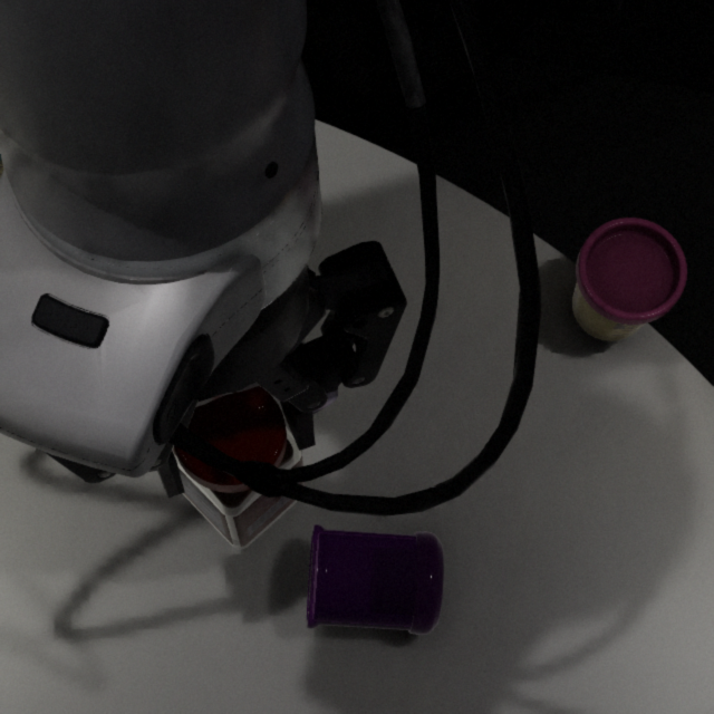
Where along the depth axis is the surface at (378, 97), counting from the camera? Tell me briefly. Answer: 164.6 cm, roughly.
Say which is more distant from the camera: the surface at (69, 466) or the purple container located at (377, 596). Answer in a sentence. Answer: That would be the purple container located at (377, 596).
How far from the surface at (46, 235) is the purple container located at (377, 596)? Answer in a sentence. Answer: I'd say 32.4 cm.
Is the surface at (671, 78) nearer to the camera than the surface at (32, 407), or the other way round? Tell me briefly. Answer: The surface at (32, 407).
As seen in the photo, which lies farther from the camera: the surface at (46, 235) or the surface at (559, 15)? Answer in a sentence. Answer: The surface at (559, 15) is the more distant one.
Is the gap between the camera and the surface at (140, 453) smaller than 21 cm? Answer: No.
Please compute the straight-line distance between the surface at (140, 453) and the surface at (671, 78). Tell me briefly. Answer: Roughly 128.5 cm.
